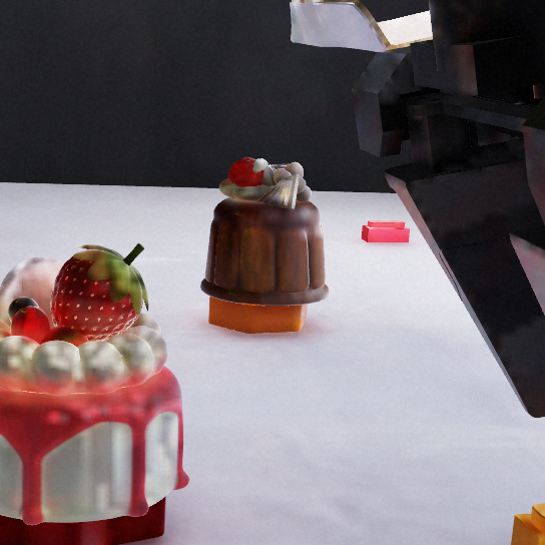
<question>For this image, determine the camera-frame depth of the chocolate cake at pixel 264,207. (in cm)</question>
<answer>Around 53.7 centimetres.</answer>
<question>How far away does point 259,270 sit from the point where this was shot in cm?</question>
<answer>Around 53.6 centimetres.</answer>
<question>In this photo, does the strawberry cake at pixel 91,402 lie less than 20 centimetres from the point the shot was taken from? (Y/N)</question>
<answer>N.</answer>
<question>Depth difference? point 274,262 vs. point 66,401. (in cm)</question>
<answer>Around 25.6 centimetres.</answer>
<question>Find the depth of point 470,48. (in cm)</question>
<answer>Around 23.4 centimetres.</answer>
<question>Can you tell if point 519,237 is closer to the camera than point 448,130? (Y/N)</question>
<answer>Y.</answer>
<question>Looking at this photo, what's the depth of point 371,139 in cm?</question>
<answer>Around 32.9 centimetres.</answer>
